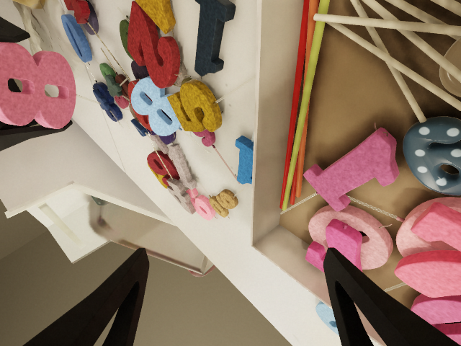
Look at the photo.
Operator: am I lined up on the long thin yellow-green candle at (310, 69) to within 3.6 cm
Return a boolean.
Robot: False
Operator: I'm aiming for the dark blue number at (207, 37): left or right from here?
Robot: Left.
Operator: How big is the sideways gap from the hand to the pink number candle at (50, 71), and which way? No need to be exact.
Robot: 15 cm to the left.
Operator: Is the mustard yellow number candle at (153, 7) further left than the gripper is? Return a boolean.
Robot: True
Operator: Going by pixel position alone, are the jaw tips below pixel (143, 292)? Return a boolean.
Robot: False.
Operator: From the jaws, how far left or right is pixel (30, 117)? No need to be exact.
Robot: 16 cm to the left.
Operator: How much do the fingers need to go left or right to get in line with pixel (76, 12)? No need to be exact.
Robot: 20 cm to the left.
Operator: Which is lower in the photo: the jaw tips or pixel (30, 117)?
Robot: The jaw tips.
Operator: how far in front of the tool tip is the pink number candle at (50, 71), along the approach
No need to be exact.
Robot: ~14 cm.
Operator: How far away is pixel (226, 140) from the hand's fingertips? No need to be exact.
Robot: ~18 cm.
